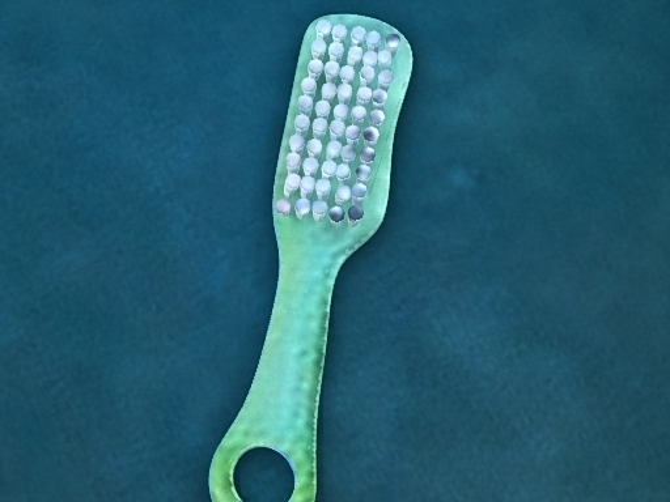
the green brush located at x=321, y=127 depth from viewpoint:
446 millimetres
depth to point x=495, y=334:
448 millimetres
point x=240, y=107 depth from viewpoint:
464 millimetres
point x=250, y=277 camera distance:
450 millimetres
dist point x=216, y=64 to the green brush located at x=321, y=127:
46 millimetres
